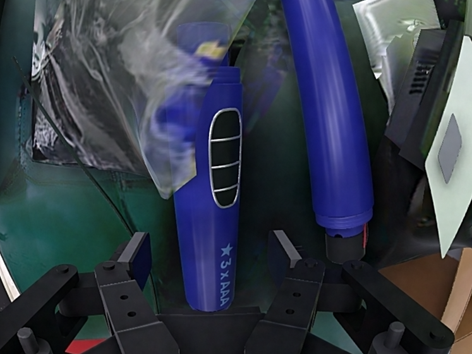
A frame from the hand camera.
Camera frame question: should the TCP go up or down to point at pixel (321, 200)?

Head up to aim at pixel (321, 200).

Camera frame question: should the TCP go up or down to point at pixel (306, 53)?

Head up to aim at pixel (306, 53).

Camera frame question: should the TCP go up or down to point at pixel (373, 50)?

Head up to aim at pixel (373, 50).

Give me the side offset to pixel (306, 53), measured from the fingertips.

0.054 m to the right, more or less.

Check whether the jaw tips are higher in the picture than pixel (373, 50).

No.

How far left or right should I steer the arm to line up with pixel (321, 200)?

Probably 0.066 m to the right.

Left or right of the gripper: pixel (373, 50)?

Looks like right.

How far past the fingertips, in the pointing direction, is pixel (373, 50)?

0.010 m along the approach axis.

